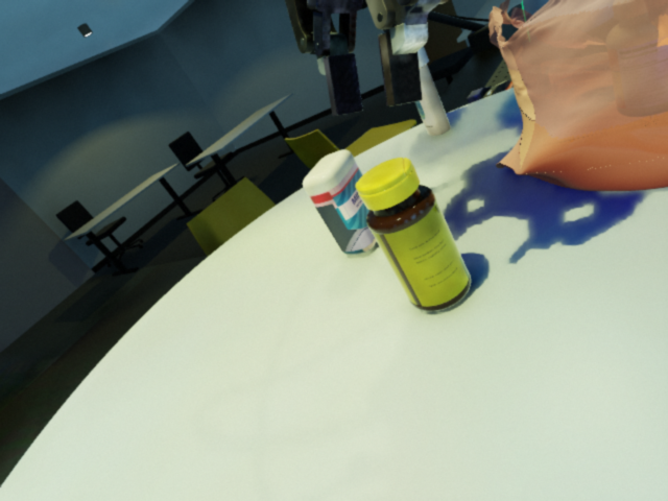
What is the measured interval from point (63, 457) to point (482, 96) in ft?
2.576

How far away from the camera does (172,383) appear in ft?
1.321

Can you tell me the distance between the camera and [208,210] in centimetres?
151.9

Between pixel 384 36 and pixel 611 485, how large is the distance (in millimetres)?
232

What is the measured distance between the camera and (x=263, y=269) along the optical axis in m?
0.510

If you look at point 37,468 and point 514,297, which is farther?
point 37,468

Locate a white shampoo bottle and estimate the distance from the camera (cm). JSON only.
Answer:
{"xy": [431, 117], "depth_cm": 56.3}

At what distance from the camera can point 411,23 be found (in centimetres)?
20.6

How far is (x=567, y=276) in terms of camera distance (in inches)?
10.52

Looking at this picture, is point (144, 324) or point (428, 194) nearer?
point (428, 194)

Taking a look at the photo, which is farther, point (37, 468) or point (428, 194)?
point (37, 468)

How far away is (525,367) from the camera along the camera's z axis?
0.230 metres

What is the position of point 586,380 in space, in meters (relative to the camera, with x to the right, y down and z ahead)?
(0.128, 0.066, 0.208)

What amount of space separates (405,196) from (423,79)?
1.133 ft

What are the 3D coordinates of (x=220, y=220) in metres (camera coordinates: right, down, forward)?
(-0.428, -0.112, 1.543)

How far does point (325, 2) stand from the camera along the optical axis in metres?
0.247

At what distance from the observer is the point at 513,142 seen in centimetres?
45.1

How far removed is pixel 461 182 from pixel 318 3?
253 millimetres
